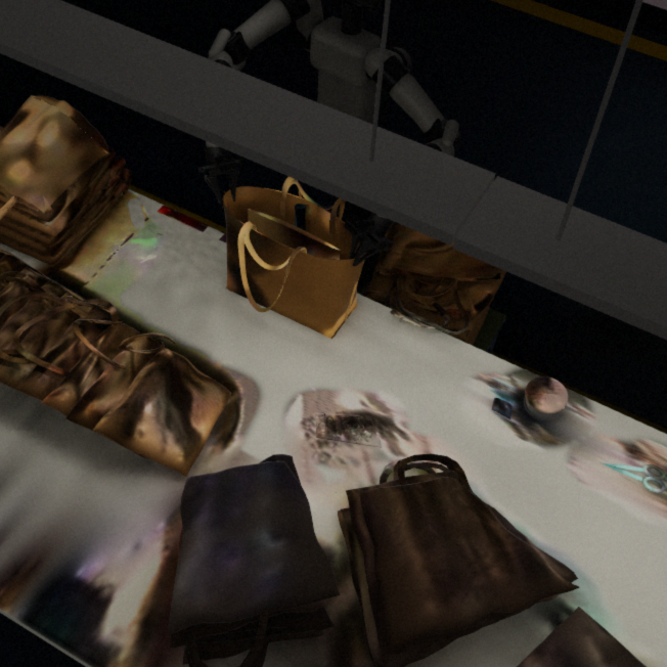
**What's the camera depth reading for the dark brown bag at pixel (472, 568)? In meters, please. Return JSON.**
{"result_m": 1.89}

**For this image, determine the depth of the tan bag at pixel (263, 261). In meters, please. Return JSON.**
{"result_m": 2.30}

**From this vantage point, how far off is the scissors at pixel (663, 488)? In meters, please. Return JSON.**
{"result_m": 2.21}

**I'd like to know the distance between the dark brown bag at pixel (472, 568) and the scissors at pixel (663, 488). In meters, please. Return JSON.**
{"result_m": 0.62}

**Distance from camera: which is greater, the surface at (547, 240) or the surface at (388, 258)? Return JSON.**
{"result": "surface at (388, 258)"}

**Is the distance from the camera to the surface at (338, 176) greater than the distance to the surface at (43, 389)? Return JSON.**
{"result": false}

